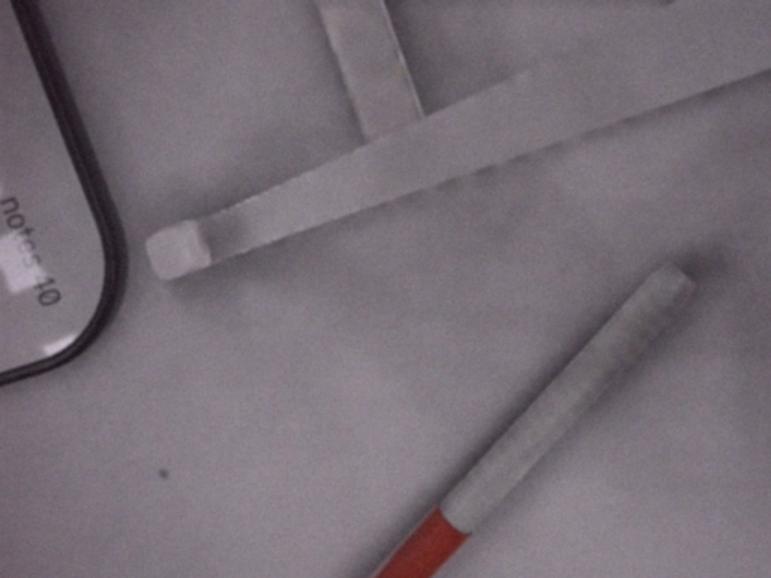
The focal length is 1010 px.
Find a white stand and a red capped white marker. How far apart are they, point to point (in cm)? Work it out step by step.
White stand: at (611, 65), depth ≈ 11.8 cm
Red capped white marker: at (509, 457), depth ≈ 23.9 cm
Difference in the image plane ≈ 6.5 cm
Depth difference = 23.9 - 11.8 = 12.1 cm
Total distance = √(difference in the image plane² + depth difference²) = √(6.5² + 12.1²) = 13.7 cm
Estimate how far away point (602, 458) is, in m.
0.249
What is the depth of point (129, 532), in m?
0.265
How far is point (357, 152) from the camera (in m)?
0.172
